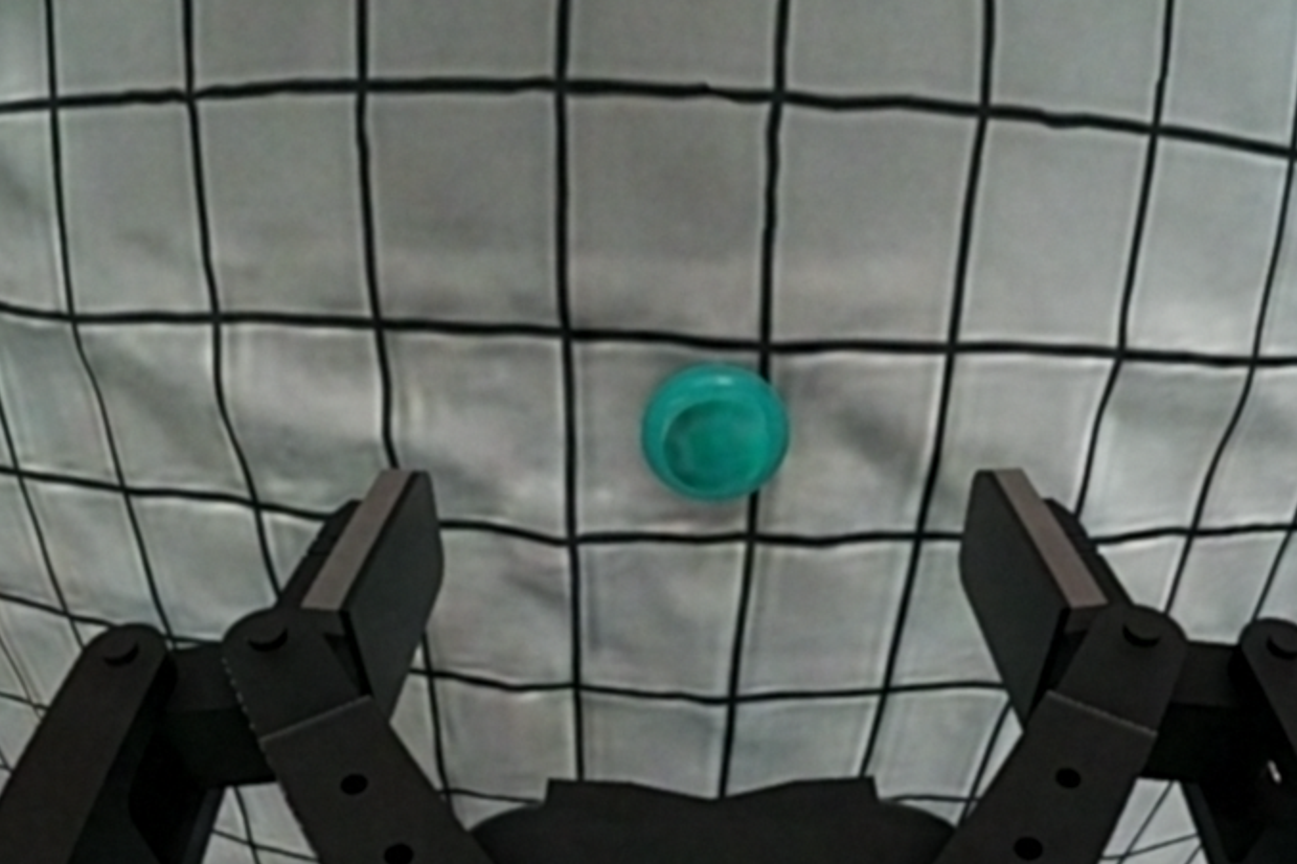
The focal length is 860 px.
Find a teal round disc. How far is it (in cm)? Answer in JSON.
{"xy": [734, 409], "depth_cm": 16.0}
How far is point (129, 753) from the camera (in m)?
0.07
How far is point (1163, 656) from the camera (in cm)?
8.2
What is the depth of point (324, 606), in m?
0.09
